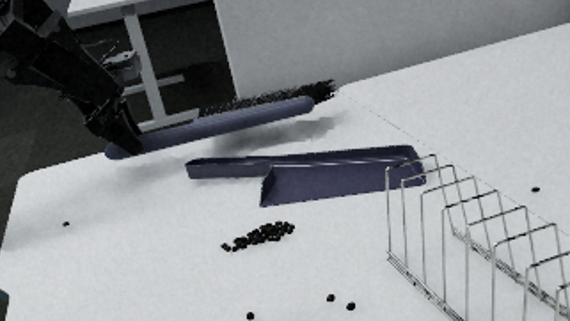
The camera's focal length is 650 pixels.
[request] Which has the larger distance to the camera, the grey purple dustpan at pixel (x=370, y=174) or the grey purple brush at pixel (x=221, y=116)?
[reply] The grey purple brush
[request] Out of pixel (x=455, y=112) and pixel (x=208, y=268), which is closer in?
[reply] Pixel (x=208, y=268)
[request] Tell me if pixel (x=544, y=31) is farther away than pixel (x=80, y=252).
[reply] Yep
